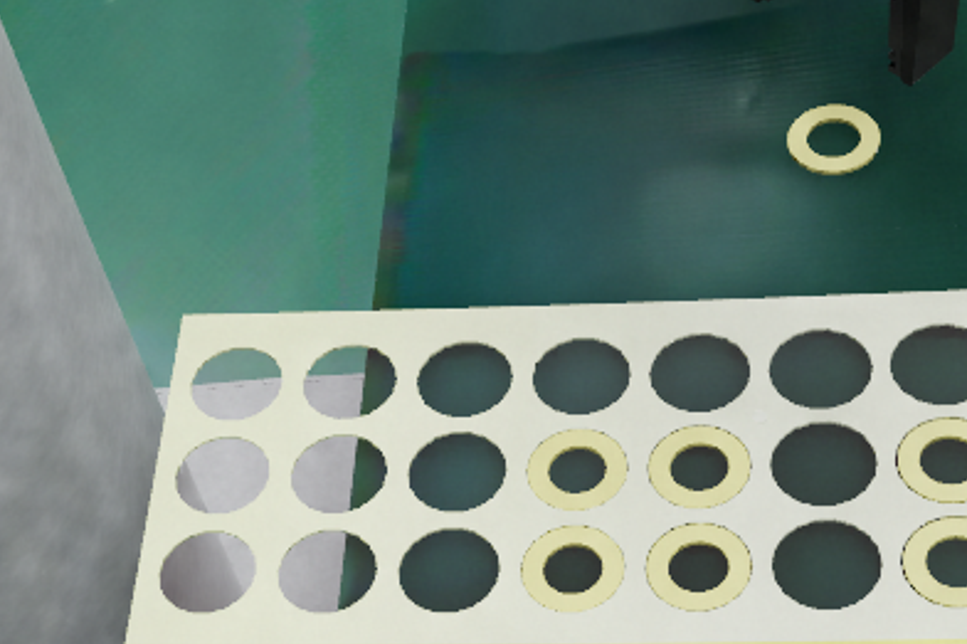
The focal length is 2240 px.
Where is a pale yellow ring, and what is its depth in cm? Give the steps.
Location: (805, 154)
Opposite edges: (786, 140), (880, 140)
Apparent size = 880 - 786 = 94 px
Actual size: about 2.4 cm
Depth = focal length * actual size / apparent size = 2240 * 2.4 / 94 = 57.2 cm
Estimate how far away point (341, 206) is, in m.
1.615
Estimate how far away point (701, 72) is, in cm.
60.5
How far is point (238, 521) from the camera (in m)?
0.535
